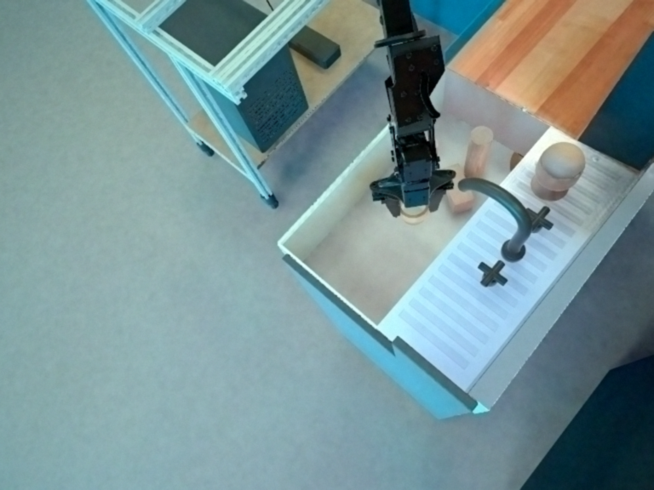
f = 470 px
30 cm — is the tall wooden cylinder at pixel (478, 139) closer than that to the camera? no
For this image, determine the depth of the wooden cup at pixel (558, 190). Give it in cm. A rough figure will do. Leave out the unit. 53
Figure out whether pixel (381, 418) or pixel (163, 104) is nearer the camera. pixel (381, 418)
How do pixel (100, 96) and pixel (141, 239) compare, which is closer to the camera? pixel (141, 239)
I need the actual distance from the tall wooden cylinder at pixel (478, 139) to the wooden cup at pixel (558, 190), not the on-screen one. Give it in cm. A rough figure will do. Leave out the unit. 13
